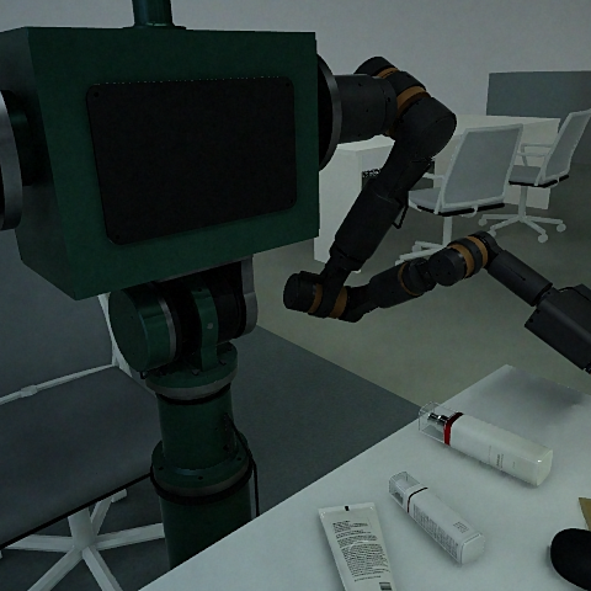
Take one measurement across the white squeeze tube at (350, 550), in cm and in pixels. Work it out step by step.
True span: about 5.1 cm
Edge pixels: (333, 555), (383, 543)
Span in pixels = sqrt((383 - 333)^2 + (555 - 543)^2) = 51 px
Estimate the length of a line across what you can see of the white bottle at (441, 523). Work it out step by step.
True span: about 3.5 cm
Edge pixels: (431, 535), (454, 511)
Span in pixels = sqrt((454 - 431)^2 + (535 - 511)^2) = 33 px
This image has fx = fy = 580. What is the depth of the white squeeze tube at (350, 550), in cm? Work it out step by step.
Distance from the camera = focal length * true span / span in pixels = 580 * 5.1 / 51 = 58.0 cm
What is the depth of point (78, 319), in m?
1.52
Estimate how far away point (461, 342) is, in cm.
267.7
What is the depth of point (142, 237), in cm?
57.9
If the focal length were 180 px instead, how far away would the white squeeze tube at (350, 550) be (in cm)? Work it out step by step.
Distance from the camera = focal length * true span / span in pixels = 180 * 5.1 / 51 = 18.0 cm
